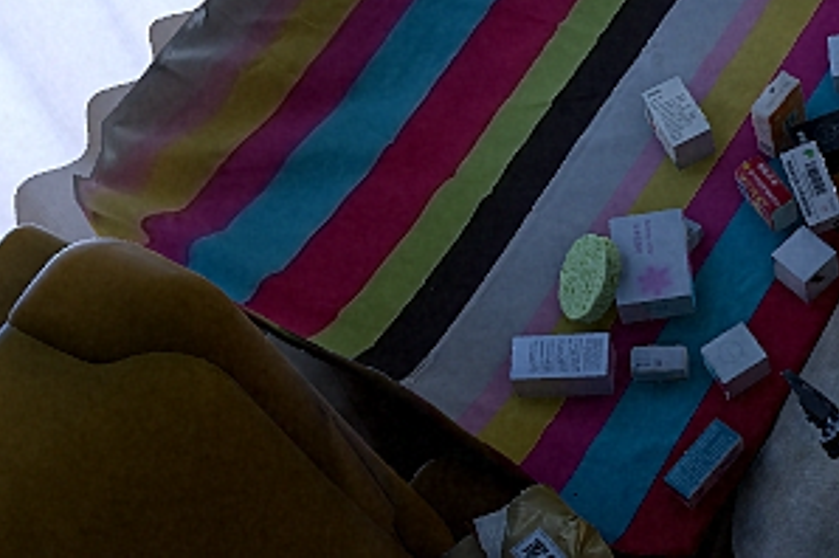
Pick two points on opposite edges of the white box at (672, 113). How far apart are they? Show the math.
Real size ≈ 8.0 cm
Edges: (656, 86), (701, 160)
Size in the image = √((701 - 656)² + (160 - 86)²) = 87 px
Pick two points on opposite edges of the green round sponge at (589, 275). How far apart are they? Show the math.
Real size ≈ 7.6 cm
Edges: (582, 321), (597, 234)
Size in the image = √((597 - 582)² + (321 - 234)²) = 88 px
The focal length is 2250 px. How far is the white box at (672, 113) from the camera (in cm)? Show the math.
Depth = focal length × real size / size in the image = 2250 × 8.0 / 87 = 206.9 cm
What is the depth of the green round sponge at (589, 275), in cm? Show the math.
Depth = focal length × real size / size in the image = 2250 × 7.6 / 88 = 194.3 cm
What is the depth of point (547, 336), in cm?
195.0
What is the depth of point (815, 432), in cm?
186.8
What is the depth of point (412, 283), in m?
2.028
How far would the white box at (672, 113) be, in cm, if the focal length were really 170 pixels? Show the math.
Depth = focal length × real size / size in the image = 170 × 8.0 / 87 = 15.6 cm
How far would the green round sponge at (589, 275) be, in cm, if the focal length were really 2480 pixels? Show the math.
Depth = focal length × real size / size in the image = 2480 × 7.6 / 88 = 214.2 cm
